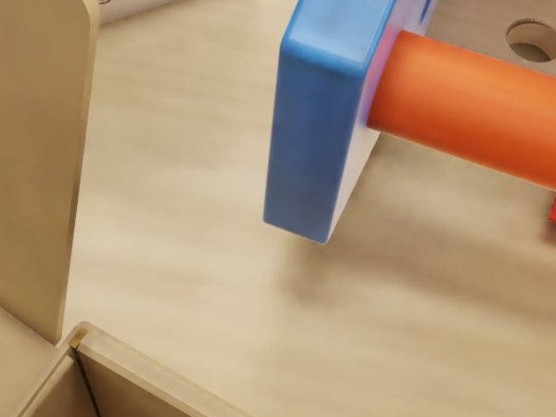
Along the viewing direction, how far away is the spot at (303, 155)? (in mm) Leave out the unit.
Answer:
170
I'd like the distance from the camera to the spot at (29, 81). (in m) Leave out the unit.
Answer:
0.10
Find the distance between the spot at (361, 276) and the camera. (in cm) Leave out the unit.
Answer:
23
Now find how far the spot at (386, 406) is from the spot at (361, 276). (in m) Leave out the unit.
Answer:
0.03
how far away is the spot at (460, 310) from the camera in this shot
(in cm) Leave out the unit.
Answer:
22
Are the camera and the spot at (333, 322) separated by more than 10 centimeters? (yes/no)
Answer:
Yes.
